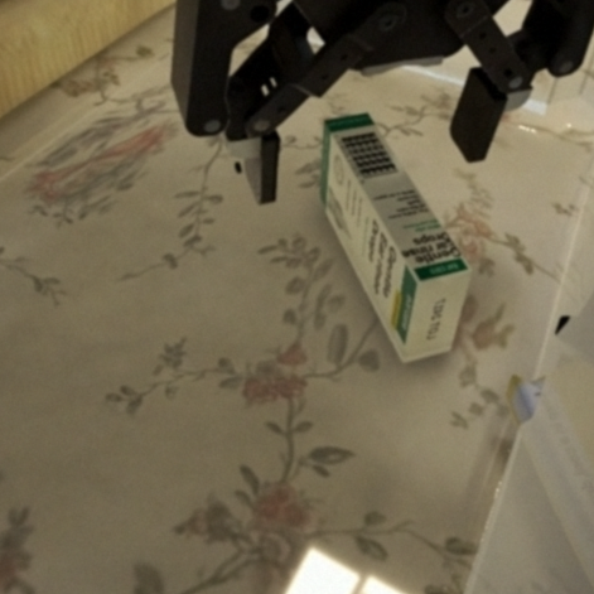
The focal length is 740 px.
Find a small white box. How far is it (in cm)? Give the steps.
Position in the image: (371, 194)
Opposite edges: (335, 117), (452, 342)
Size in the image = √((452 - 335)² + (342 - 117)²) = 254 px
True size ≈ 11.1 cm
Depth = focal length · true size / size in the image = 740 · 11.1 / 254 = 32.3 cm
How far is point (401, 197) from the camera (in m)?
0.30
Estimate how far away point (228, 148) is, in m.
0.26
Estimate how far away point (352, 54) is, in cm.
23.5
